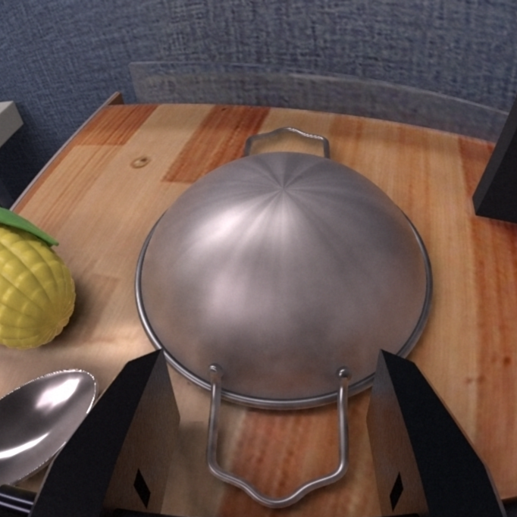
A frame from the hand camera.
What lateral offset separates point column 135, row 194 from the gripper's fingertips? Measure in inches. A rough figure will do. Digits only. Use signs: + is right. -2
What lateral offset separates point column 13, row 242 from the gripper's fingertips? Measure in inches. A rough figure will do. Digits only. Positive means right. -3
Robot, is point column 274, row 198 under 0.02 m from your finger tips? No.
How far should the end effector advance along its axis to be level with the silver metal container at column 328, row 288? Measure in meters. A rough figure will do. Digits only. 0.02
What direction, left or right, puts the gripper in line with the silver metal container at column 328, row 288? right
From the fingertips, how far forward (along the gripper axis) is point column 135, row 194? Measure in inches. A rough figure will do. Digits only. 3
